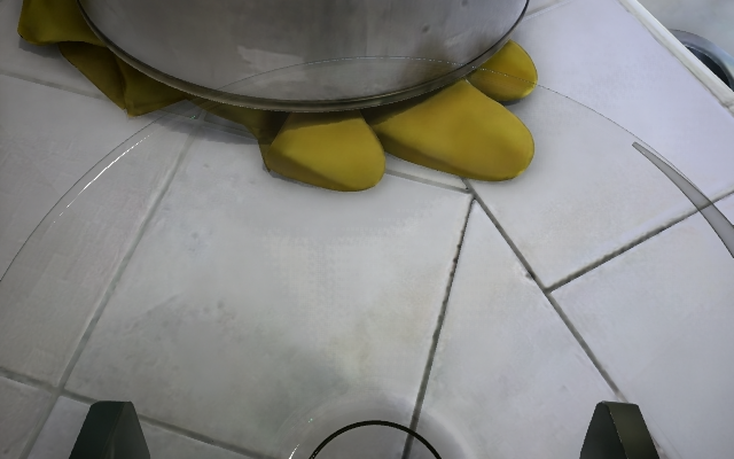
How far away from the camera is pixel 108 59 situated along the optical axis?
264 millimetres

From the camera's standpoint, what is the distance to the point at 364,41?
0.20 meters

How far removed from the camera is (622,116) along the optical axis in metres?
0.25

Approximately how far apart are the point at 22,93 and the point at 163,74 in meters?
0.08

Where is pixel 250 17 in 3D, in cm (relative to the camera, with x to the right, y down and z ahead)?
(-3.4, -6.3, 19.2)

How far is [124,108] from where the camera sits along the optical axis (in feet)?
0.83

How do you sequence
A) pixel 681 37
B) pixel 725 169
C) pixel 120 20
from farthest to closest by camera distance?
pixel 681 37, pixel 725 169, pixel 120 20

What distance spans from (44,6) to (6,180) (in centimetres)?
7.7

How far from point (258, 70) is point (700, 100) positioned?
0.17 m

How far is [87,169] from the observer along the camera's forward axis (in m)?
0.24

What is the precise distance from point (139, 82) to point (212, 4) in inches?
2.99

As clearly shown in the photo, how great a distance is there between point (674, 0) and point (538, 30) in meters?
0.33

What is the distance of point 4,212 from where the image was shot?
232mm

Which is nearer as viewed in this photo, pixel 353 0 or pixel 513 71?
pixel 353 0

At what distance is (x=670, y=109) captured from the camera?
25.3cm

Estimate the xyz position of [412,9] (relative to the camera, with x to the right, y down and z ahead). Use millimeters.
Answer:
(14, -67, 198)

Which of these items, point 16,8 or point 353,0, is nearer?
point 353,0

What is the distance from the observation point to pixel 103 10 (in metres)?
0.22

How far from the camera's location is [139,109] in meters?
0.25

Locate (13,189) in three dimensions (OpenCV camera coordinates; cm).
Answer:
(-12.9, -1.4, 23.7)

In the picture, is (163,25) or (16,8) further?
(16,8)

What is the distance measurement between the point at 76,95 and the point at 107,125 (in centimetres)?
2.1

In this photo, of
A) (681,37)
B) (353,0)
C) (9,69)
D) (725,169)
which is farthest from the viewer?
(681,37)
